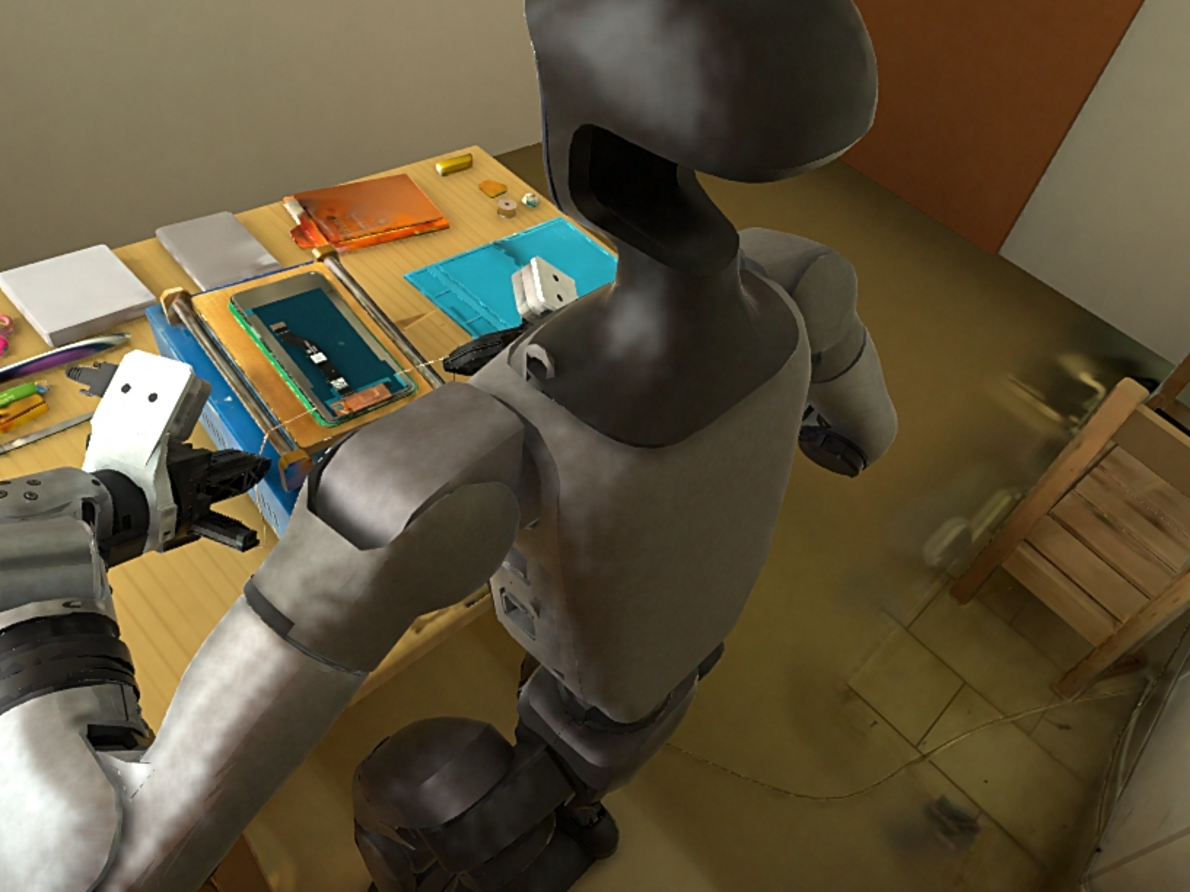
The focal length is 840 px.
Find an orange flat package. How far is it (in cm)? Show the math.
Position in the image: (324, 223)
Edges: (293, 227), (431, 202)
Span in pixels = √((431 - 293)² + (227 - 202)²) = 140 px
True span ≈ 15.3 cm
Depth = focal length · true span / span in pixels = 840 · 15.3 / 140 = 91.8 cm
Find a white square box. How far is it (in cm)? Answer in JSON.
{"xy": [54, 286], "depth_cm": 77.5}
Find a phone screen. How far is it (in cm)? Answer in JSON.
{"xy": [315, 335], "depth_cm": 68.1}
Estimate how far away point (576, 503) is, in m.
0.400
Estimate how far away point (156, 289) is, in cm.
83.0
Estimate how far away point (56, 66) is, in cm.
151.5
